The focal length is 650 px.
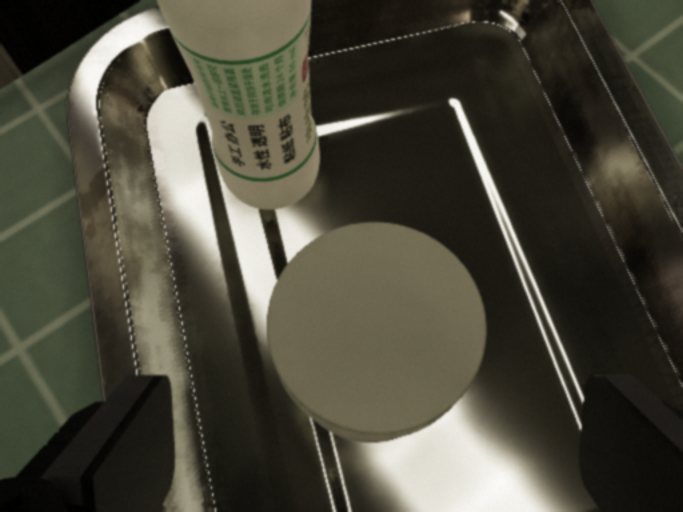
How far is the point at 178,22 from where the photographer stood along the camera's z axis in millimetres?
138

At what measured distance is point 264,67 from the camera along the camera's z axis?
149mm

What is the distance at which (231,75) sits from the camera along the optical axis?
150 millimetres

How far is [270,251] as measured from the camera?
0.213 meters

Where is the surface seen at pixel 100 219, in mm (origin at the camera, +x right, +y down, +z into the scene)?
(-74, -11, 201)

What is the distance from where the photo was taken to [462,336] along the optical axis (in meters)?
0.154

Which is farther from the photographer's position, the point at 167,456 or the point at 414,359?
the point at 414,359

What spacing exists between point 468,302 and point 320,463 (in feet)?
0.224

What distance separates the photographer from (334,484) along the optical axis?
0.185 m

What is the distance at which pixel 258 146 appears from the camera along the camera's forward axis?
0.180m

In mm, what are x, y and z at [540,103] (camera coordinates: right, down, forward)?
(73, -56, 236)

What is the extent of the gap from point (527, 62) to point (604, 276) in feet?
0.287

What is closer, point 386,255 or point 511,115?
point 386,255

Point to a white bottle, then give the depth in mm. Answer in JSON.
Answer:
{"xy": [252, 150], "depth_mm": 182}

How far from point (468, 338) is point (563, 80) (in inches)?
4.90

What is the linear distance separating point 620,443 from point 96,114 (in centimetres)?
18.5

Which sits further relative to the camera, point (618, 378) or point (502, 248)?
point (502, 248)

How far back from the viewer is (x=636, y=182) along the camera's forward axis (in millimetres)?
210
